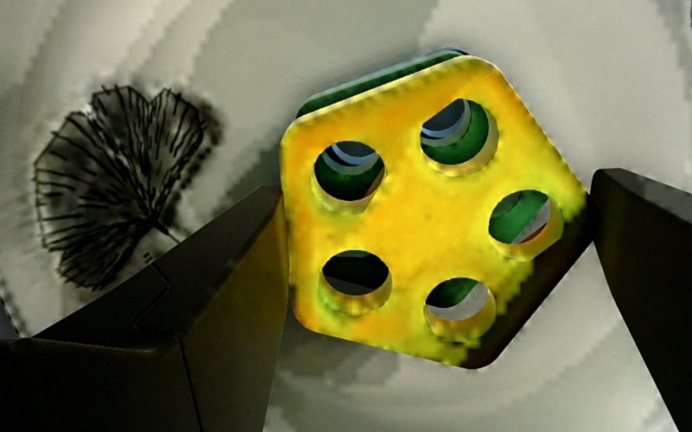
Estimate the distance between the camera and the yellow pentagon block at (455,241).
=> 10.7 cm.
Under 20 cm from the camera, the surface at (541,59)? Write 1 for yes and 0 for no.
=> 1
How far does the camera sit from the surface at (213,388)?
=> 7.0 cm.
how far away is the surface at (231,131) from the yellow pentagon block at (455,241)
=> 6.1 cm.
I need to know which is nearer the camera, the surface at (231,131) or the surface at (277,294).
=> The surface at (277,294).
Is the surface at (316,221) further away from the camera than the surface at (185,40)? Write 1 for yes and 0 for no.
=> 0
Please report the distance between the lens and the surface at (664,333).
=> 8.8 cm.
